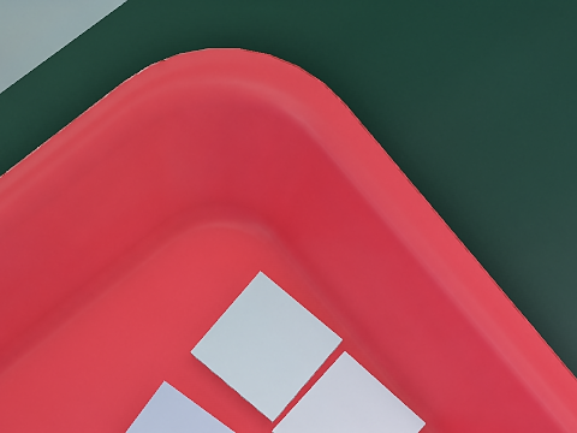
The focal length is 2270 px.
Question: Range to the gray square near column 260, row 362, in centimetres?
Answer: 44.1

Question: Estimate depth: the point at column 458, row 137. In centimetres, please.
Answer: 45.6

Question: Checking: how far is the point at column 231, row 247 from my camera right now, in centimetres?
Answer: 44.8

